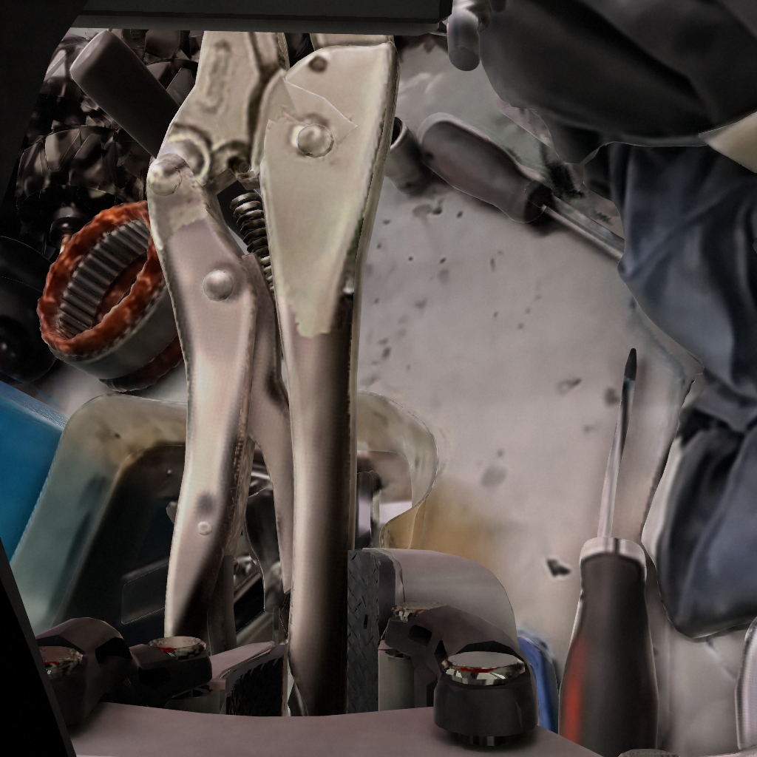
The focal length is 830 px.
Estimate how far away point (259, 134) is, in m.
0.157
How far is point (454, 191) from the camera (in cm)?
50.2
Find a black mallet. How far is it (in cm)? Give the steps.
Location: (135, 112)
Edge pixels: (107, 115), (150, 72)
Size in the image = √((150 - 107)² + (115 - 72)²) = 61 px
Actual size ≈ 3.1 cm
Distance from the camera = focal length · actual size / size in the image = 830 · 3.1 / 61 = 42.2 cm
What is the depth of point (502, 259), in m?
0.458
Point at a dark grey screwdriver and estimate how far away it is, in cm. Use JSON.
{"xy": [434, 137], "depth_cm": 48.9}
